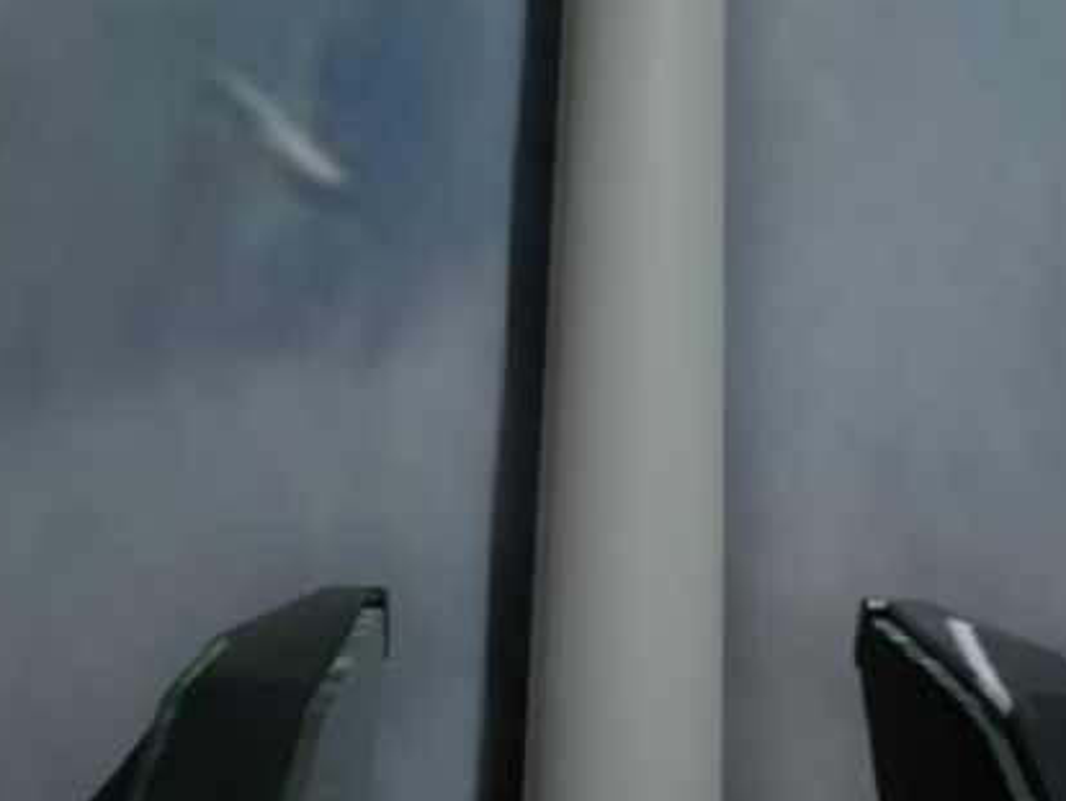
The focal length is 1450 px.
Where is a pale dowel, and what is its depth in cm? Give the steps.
Pixel: (608, 431)
Opposite edges: (540, 429), (722, 430)
Span in pixels = sqrt((722 - 540)**2 + (430 - 429)**2) = 182 px
Real span ~ 1.6 cm
Distance from the camera = focal length * real span / span in pixels = 1450 * 1.6 / 182 = 12.7 cm
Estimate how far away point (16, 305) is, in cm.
13.7
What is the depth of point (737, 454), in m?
0.14
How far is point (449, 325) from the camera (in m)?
0.14
